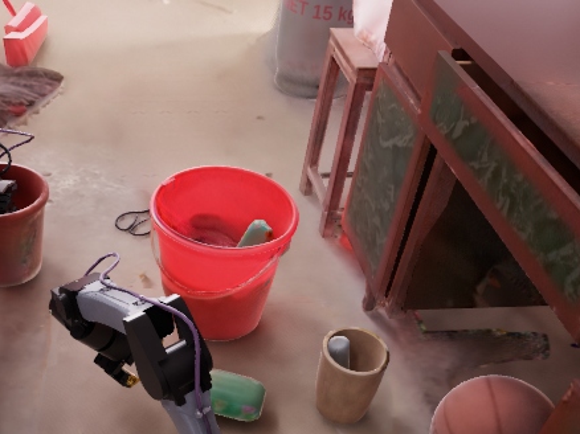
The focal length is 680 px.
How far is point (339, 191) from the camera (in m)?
1.719
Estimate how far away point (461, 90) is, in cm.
96.4
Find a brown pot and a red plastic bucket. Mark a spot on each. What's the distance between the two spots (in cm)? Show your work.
Brown pot: pixel (339, 402), depth ≈ 130.5 cm
Red plastic bucket: pixel (225, 299), depth ≈ 137.7 cm
Gap across the image ≈ 29.8 cm
Depth gap = 137.7 − 130.5 = 7.2 cm
Straight-line distance = √(gap across the image² + depth gap²) = √(29.8² + 7.2²) = 30.7 cm
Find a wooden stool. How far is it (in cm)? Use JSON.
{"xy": [355, 60], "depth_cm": 151.0}
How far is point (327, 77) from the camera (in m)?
1.701
